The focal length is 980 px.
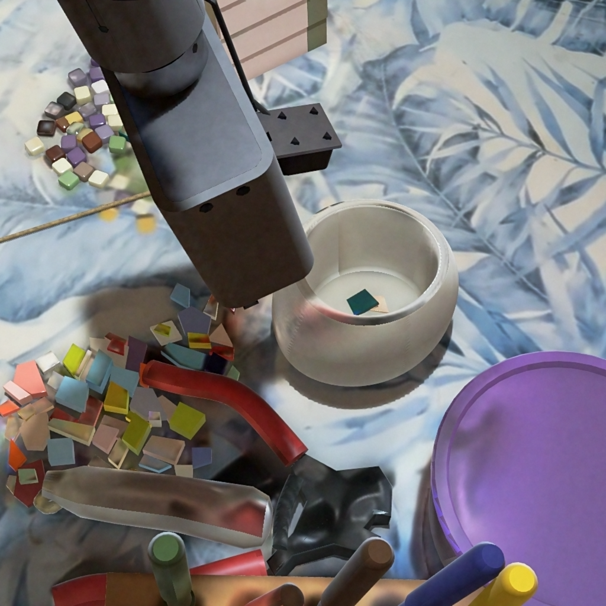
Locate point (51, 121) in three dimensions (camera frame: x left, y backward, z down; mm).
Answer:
(177, -688, -128)

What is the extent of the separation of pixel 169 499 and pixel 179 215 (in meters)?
0.232

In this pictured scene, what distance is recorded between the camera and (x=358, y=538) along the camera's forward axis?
54.2cm

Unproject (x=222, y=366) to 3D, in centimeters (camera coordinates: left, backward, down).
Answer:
(4.9, -59.8, 3.9)

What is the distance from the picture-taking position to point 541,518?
0.500m

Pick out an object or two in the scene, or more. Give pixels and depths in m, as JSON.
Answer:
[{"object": "red handled tile nippers", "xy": [341, 494], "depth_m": 0.553}, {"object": "white ceramic cup", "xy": [350, 231], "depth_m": 0.594}, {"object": "loose lime tile", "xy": [71, 357], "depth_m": 0.601}, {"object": "brown marker", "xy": [347, 587], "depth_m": 0.421}, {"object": "dark blue rod", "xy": [452, 579], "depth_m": 0.412}]

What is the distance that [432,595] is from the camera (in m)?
0.428

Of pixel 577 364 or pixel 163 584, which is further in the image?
pixel 577 364

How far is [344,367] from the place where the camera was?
558mm

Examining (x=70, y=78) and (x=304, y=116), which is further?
(x=70, y=78)

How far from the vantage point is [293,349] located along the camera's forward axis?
0.568 meters

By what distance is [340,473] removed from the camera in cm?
55.8

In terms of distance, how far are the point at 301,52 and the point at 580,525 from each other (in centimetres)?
40.8

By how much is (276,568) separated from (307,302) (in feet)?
0.482

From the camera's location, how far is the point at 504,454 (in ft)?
1.692

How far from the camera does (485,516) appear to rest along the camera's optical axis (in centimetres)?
49.9

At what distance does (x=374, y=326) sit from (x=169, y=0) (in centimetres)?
25.1

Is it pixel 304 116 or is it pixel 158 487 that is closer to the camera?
pixel 304 116
